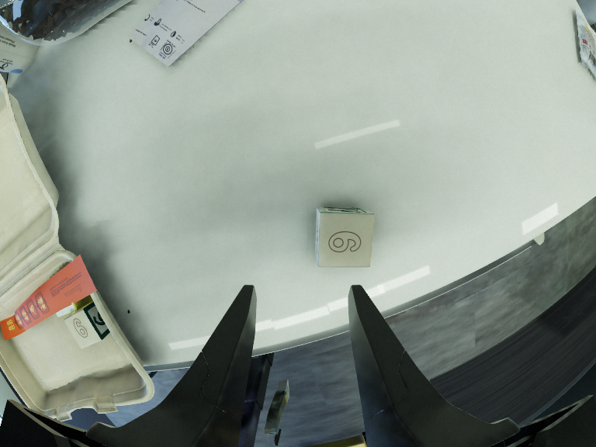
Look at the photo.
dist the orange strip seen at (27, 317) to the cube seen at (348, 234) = 321mm
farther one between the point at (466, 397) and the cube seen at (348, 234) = the point at (466, 397)
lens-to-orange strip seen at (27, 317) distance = 152mm
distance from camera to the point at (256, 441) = 1286mm
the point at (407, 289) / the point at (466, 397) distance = 1869mm
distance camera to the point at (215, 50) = 148mm
